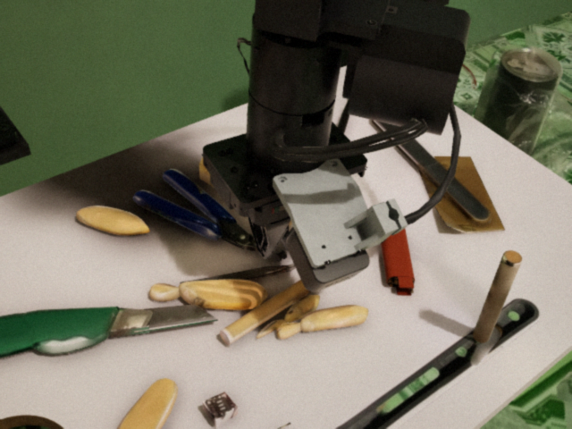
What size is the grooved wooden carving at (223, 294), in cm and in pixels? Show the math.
Actual size ~ 8.9 cm
Edge pixels: (149, 294), (267, 294)
Apparent size = 267 - 149 = 118 px
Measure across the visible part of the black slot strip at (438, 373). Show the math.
Actual size ~ 2.5 cm
Edge pixels: (428, 359), (449, 388)
Apparent size = sqrt((449 - 428)**2 + (388 - 359)**2) = 36 px
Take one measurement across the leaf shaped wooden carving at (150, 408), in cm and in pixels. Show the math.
Actual size ~ 2.4 cm
Edge pixels: (138, 398), (165, 421)
Apparent size = sqrt((165 - 138)**2 + (421 - 398)**2) = 35 px
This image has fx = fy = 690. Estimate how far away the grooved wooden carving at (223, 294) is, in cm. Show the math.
Distance = focal length * actual size / apparent size = 690 * 8.9 / 118 = 52.0 cm
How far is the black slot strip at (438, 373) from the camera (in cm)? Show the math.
Distance = focal length * actual size / apparent size = 690 * 2.5 / 36 = 47.9 cm
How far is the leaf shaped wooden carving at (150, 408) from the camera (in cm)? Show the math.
Distance = focal length * actual size / apparent size = 690 * 2.4 / 35 = 47.3 cm
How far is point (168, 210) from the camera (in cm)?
57.7
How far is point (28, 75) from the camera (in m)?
0.842
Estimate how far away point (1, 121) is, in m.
0.643
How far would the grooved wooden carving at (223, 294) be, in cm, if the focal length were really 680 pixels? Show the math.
Distance = focal length * actual size / apparent size = 680 * 8.9 / 118 = 51.3 cm
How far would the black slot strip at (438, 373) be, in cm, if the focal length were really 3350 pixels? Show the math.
Distance = focal length * actual size / apparent size = 3350 * 2.5 / 36 = 232.6 cm
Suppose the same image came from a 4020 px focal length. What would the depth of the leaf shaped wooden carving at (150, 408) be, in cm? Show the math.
Distance = focal length * actual size / apparent size = 4020 * 2.4 / 35 = 275.7 cm
